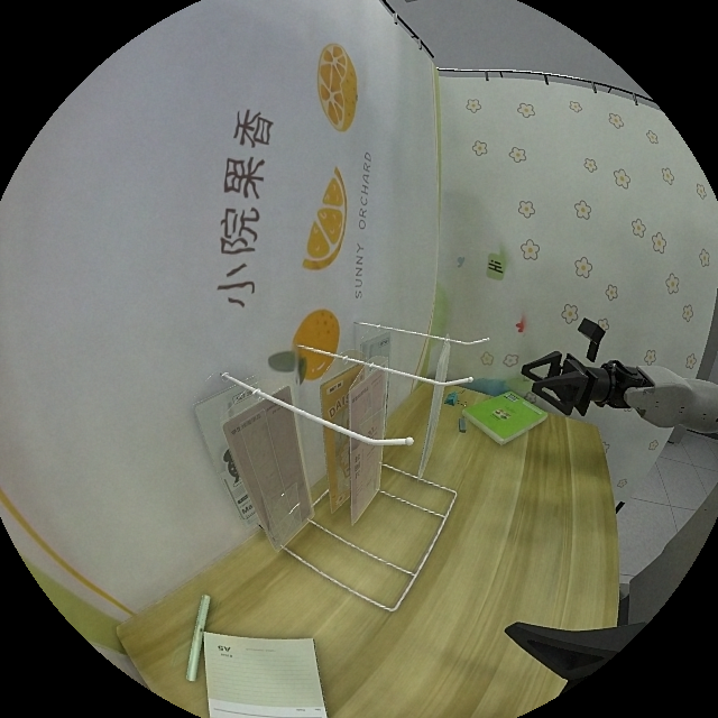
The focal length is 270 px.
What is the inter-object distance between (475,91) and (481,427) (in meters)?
0.962

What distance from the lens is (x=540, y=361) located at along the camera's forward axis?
1.218ft

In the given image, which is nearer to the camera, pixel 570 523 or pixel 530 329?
pixel 570 523

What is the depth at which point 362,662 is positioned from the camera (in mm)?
173

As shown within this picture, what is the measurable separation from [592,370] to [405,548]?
407 mm

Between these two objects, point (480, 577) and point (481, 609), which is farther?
point (480, 577)

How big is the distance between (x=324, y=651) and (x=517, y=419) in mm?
661

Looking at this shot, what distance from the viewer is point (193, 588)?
235mm

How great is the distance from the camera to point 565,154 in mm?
414

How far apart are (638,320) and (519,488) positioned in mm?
572

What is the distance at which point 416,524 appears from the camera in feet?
1.252

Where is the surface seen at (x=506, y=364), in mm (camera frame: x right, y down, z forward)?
(435, 15, 717)

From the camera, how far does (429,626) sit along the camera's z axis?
0.216m

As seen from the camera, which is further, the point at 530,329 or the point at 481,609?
the point at 530,329

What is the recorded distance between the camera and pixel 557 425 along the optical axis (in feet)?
1.967

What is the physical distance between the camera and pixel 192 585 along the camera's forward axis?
0.787 feet

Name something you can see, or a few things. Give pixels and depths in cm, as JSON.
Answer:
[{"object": "translucent ruler set packet", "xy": [274, 458], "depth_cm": 24.5}, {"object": "green notebook", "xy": [522, 414], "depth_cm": 63.5}]

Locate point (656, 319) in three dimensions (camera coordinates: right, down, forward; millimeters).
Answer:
(817, -109, 407)
